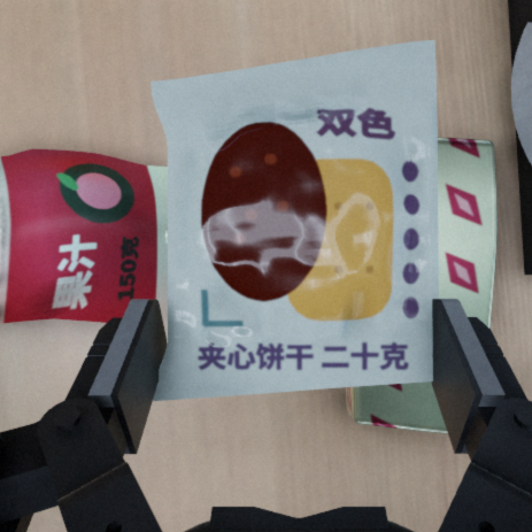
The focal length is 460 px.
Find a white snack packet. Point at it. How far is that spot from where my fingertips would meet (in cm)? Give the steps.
Where the fingertips would meet: pixel (294, 314), depth ≈ 14.1 cm
White snack packet: pixel (249, 148), depth ≈ 12.7 cm
Forward = object depth − fingertip depth = 12.7 − 14.1 = -1.4 cm
Right of the fingertips ≈ -1.2 cm
Down from the fingertips ≈ -4.7 cm
Total distance = √(forward² + right² + down²) = √((-1.4)² + (-1.2)² + (-4.7)²) = 5.0 cm
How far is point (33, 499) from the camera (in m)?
0.10
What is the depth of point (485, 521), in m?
0.07
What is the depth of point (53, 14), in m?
0.25
